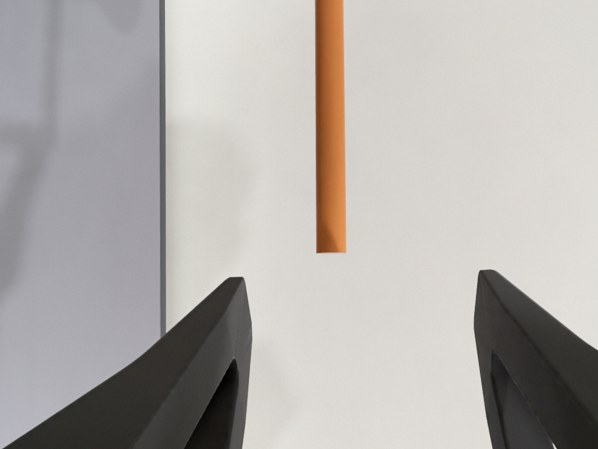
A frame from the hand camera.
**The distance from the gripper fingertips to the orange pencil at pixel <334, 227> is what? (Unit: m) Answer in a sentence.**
The distance from the fingertips to the orange pencil at pixel <334, 227> is 0.034 m.

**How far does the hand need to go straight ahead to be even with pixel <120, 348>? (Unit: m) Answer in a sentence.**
The gripper's remaining advance to be level with pixel <120, 348> is 0.140 m.

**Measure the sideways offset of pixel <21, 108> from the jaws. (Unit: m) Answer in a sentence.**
The side offset from the fingertips to pixel <21, 108> works out to 0.149 m left.

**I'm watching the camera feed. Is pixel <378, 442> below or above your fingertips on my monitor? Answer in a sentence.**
In the shot, pixel <378, 442> is below the fingertips.

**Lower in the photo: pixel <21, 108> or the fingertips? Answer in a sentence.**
In the photo, the fingertips appear lower than pixel <21, 108>.

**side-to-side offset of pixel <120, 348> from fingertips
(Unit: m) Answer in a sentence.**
Compared with the fingertips, pixel <120, 348> sits off to the side by 0.118 m left.

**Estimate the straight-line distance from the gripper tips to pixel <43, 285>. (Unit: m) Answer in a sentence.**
The distance from the fingertips to pixel <43, 285> is 0.220 m.

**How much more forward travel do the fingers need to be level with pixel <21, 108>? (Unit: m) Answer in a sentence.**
The approach-axis offset between the TCP and pixel <21, 108> is 0.173 m.

